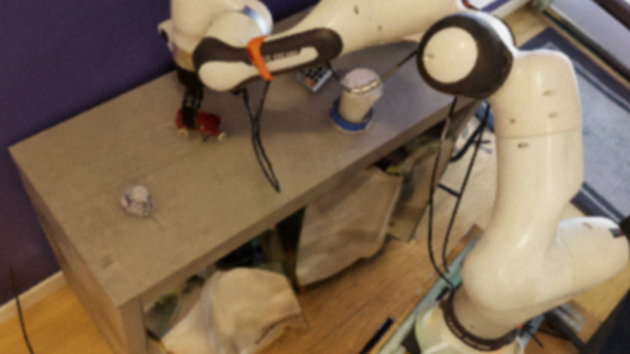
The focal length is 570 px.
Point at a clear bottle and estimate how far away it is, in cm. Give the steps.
Position in the image: (132, 206)
Endpoints: (117, 191), (153, 209)
Span in the image = sqrt((153 - 117)^2 + (209 - 191)^2) = 40 px
Real span: about 8.4 cm
Depth = focal length * real span / span in the image = 570 * 8.4 / 40 = 119.7 cm
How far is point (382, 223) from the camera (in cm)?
185.4
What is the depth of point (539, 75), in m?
0.742
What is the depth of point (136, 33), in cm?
123.6
